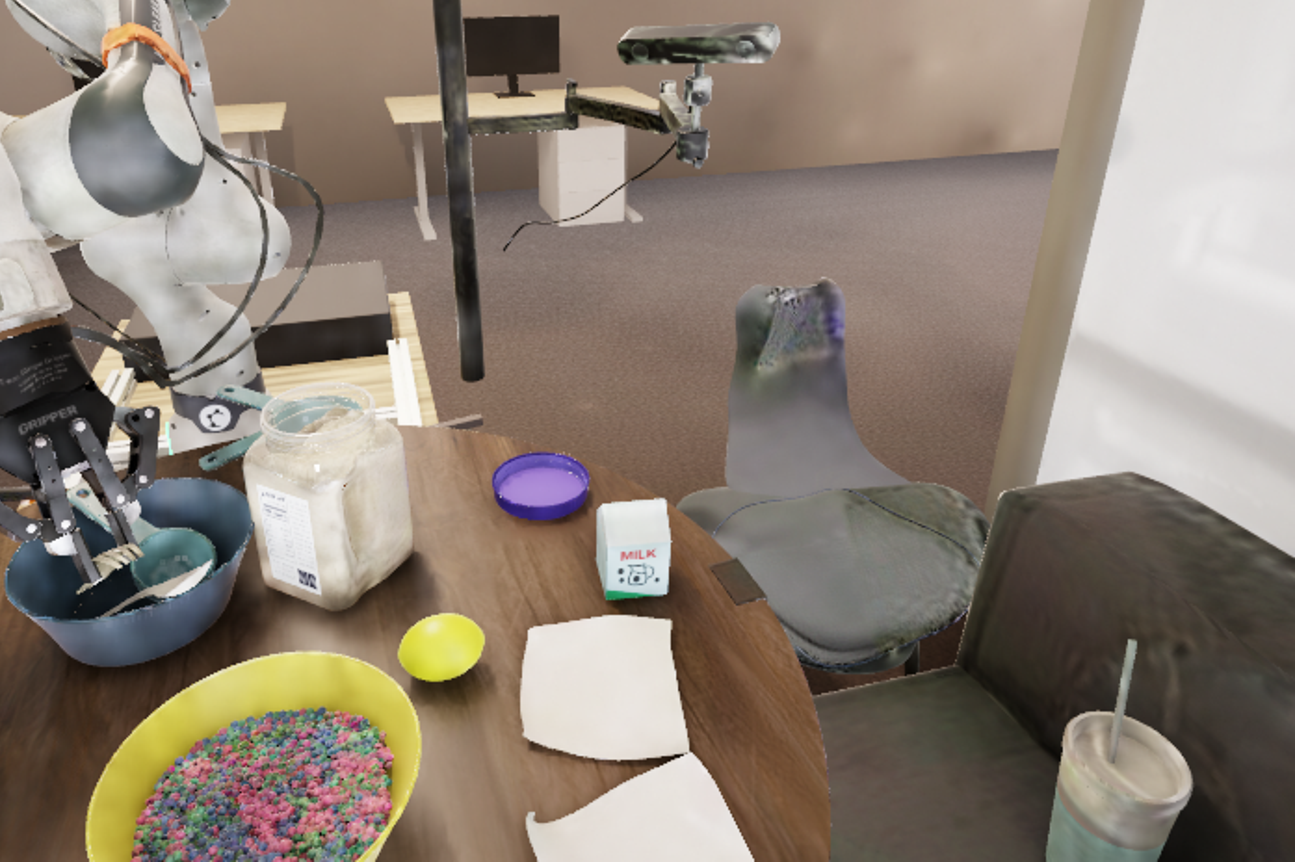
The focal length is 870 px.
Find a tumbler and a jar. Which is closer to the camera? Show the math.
Tumbler: pixel (1132, 796), depth ≈ 103.8 cm
Jar: pixel (339, 459), depth ≈ 65.8 cm
Compare the depths: 65.8 < 103.8
Closer: jar
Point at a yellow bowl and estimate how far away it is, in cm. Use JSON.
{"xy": [125, 805], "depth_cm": 48.3}
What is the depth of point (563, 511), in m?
0.802
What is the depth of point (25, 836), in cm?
51.6
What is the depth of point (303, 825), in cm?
48.5
